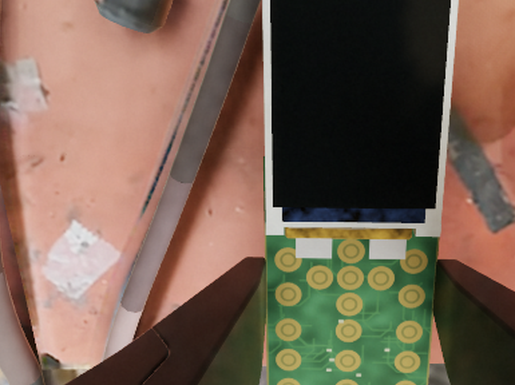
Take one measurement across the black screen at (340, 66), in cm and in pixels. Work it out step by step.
True size ~ 3.2 cm
Opposite edges: (263, 66), (453, 66)
Size in pixels = 453 - 263 = 190 px
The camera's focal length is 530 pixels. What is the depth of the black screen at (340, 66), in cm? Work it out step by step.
Depth = focal length * true size / size in pixels = 530 * 3.2 / 190 = 8.9 cm
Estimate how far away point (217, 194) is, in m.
0.130
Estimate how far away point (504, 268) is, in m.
0.134
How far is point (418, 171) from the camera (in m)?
0.094
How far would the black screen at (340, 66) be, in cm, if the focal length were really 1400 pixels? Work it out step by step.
Depth = focal length * true size / size in pixels = 1400 * 3.2 / 190 = 23.6 cm
